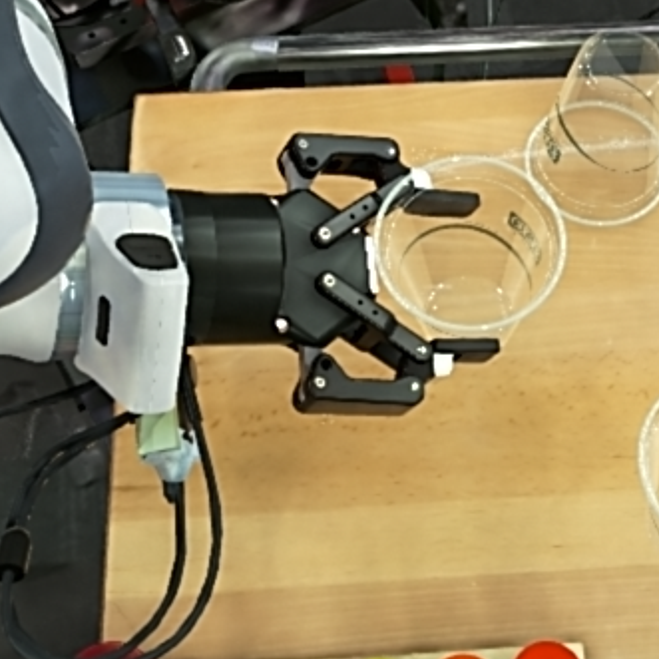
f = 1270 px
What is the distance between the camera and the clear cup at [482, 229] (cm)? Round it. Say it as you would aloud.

Sixty-eight centimetres

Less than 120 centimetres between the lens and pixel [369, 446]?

Yes

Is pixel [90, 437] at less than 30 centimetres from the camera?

No

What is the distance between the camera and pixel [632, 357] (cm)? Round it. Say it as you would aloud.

Seventy-five centimetres

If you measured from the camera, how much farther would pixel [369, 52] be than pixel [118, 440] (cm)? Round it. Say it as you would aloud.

Thirteen centimetres

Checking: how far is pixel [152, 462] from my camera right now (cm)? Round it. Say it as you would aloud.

Sixty-six centimetres

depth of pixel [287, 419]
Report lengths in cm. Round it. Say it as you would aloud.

Seventy-four centimetres

